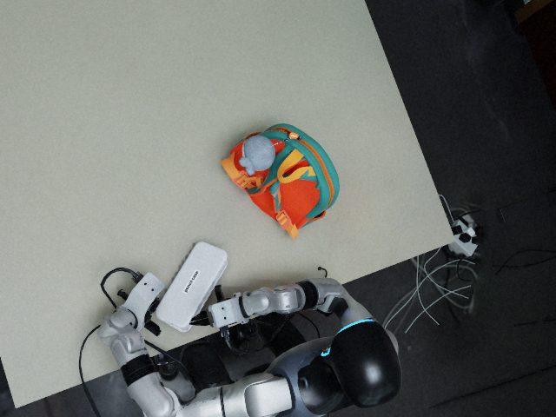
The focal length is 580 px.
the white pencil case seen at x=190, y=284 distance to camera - 1.32 meters
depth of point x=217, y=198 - 1.44 meters
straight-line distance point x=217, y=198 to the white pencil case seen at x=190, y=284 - 0.24 meters
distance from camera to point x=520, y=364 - 2.57 meters
